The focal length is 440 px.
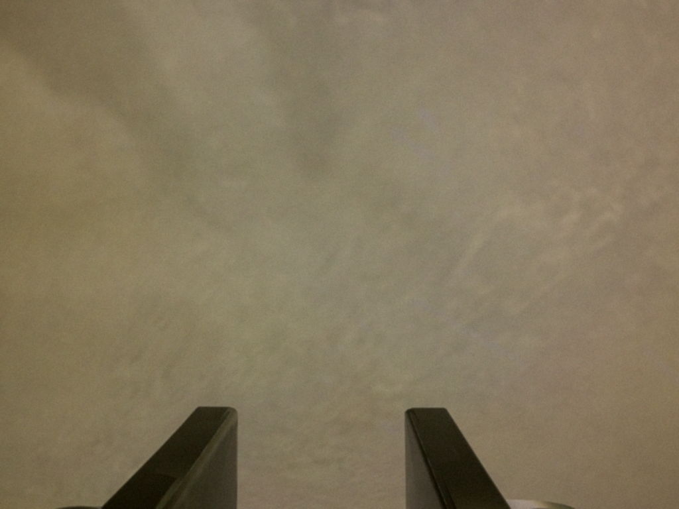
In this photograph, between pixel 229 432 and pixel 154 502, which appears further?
pixel 229 432

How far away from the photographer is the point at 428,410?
8.0cm

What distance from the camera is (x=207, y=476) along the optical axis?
0.203 feet

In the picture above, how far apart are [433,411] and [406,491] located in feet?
0.05

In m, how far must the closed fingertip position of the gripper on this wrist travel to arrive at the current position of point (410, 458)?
0.02

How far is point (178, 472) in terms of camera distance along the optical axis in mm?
56

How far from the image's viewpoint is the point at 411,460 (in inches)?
2.88

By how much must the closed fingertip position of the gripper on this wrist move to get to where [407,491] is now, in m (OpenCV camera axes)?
(0.015, 0.003, -0.004)

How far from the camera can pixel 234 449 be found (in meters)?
0.08

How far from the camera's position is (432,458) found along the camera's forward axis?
60 millimetres

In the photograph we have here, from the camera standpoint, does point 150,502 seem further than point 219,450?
No

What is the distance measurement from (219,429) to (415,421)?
3.3 centimetres

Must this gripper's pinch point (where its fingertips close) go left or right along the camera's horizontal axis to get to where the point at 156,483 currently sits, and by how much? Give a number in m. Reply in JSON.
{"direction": "left", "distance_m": 0.019}

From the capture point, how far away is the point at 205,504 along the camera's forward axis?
61 mm

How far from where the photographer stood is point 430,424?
0.07 metres

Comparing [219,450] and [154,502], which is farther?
[219,450]

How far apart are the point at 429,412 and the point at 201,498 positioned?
4.0cm

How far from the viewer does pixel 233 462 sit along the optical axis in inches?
3.10

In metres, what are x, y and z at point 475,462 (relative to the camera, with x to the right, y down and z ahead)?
(0.018, 0.028, 0.059)

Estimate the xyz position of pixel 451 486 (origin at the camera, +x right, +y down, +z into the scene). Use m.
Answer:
(0.013, 0.028, 0.053)

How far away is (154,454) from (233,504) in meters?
0.03

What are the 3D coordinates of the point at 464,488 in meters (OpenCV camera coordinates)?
(0.015, 0.028, 0.052)
